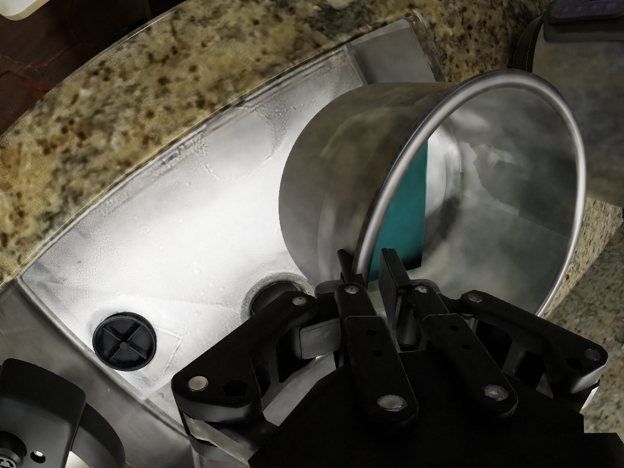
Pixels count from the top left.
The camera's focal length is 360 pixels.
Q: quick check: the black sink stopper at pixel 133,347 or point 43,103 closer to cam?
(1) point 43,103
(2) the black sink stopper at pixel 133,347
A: (1)
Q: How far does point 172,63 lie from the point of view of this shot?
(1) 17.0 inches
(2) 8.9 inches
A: (2)
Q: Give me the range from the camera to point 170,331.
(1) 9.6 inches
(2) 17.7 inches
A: (2)
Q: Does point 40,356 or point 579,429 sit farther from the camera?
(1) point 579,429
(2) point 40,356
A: (2)
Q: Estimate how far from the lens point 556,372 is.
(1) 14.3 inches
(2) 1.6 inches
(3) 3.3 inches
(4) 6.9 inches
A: (3)
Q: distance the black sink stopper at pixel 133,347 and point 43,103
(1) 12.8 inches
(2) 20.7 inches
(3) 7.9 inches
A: (1)
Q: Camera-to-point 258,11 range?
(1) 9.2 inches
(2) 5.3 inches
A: (1)
